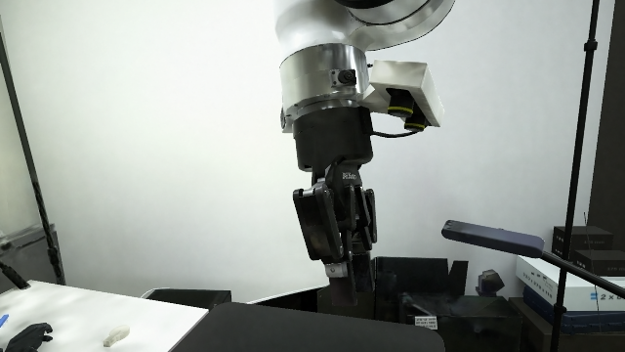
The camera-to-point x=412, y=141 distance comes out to 1.60 metres.
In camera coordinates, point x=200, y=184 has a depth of 1.73 metres.
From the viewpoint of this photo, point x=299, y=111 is 0.31 metres away.
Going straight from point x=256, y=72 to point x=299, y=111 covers 1.40 metres.
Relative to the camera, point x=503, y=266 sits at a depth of 1.68 metres.
